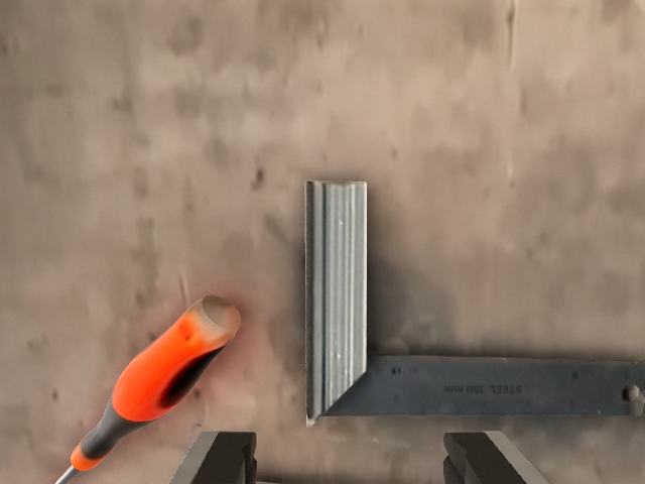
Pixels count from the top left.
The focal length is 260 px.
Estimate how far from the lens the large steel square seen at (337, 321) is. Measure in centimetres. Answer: 13.7cm
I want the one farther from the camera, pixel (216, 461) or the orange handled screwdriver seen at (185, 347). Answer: the orange handled screwdriver seen at (185, 347)
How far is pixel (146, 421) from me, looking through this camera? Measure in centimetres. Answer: 12.5cm
